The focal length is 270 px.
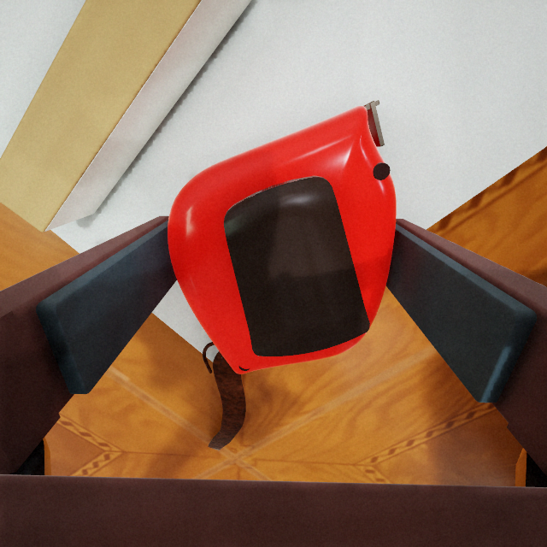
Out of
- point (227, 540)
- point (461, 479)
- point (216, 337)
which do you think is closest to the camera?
point (227, 540)

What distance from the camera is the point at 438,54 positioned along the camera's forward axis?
9.7cm

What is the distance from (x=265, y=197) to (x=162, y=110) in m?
0.064

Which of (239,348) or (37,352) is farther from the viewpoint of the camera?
(239,348)

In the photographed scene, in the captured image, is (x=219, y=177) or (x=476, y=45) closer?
(x=219, y=177)

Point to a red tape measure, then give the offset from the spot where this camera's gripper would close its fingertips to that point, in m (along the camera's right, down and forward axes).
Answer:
[314, 273], offset (0.009, 0.014, -0.030)

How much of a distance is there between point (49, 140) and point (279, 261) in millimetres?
79

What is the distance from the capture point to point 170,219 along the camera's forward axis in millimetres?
80

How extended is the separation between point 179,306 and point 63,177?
0.076 meters

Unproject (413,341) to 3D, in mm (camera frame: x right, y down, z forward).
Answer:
(90, 44, 175)

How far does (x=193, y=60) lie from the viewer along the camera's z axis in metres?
0.090

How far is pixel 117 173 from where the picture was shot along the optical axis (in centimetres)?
10.9

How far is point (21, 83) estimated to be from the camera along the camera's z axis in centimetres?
10.2

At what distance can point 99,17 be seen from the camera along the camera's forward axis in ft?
0.232

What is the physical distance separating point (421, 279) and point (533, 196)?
0.397ft

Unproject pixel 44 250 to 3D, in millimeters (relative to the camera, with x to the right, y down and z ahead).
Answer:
(-127, -13, 152)

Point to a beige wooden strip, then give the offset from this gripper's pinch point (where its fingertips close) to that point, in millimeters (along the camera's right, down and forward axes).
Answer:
[88,93], offset (-55, -37, -31)

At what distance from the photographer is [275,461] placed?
23.0cm

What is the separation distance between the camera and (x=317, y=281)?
0.080 m
